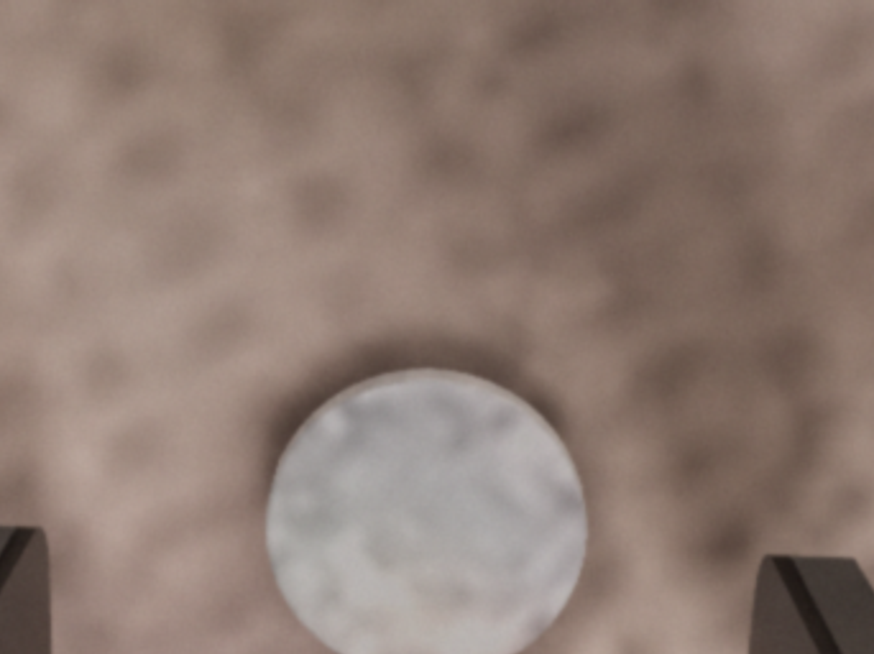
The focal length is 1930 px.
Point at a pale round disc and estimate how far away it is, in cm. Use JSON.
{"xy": [451, 565], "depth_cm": 16.7}
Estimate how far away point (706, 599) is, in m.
0.18
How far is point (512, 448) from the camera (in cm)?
16.4
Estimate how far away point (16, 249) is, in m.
0.17
